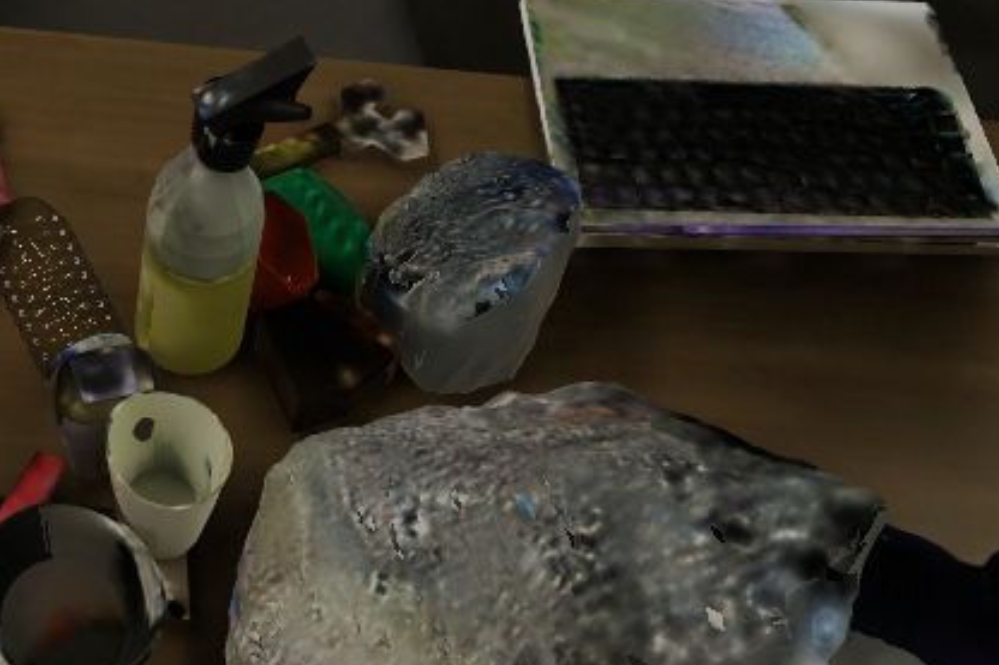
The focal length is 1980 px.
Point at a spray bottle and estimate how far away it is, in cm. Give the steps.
Position in the image: (205, 313)
Opposite edges: (143, 252), (254, 270)
Span in the image = √((254 − 143)² + (270 − 252)²) = 112 px
Physical span ≈ 6.3 cm
Depth = focal length × physical span / span in the image = 1980 × 6.3 / 112 = 111.4 cm
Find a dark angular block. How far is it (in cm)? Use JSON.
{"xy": [315, 366], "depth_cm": 115.4}
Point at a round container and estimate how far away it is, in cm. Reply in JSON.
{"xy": [22, 586], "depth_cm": 107.3}
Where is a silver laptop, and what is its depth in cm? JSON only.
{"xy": [848, 114], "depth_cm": 135.8}
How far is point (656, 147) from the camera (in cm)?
131.9
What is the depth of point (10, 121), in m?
1.297
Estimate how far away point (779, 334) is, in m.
1.251
